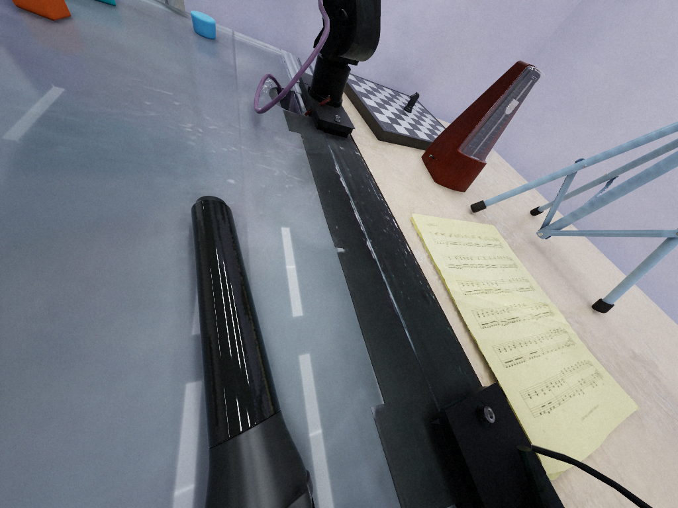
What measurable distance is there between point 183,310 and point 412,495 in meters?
0.199

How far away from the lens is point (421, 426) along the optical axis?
0.525 ft

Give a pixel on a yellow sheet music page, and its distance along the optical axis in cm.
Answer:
[557, 417], 19.8 cm

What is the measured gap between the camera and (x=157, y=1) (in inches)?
17.09

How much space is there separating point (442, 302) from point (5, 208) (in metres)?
0.383

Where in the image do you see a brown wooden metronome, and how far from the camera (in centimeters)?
[462,173], 41.6 centimeters

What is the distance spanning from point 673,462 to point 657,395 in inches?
4.10

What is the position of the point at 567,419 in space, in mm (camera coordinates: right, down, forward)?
(223, 161, 200)

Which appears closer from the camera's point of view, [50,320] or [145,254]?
[50,320]

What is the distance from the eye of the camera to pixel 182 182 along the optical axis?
20.7 cm

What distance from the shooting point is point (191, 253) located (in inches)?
6.75

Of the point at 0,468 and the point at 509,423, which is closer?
the point at 0,468

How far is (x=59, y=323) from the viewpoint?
122 mm

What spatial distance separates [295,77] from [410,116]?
0.437 m

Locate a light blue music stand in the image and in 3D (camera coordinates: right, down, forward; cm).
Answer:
(635, 182), at (46.2, -11.2, 32.1)

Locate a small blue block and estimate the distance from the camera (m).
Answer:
(204, 25), 0.402 m

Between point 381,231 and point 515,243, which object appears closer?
point 381,231

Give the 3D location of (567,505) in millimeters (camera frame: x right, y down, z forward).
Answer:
(189, 208, 170)

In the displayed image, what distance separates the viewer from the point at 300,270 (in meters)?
0.199

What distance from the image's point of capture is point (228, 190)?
8.73 inches

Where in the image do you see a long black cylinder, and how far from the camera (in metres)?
(267, 468), 0.089 metres

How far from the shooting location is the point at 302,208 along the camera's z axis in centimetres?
24.8
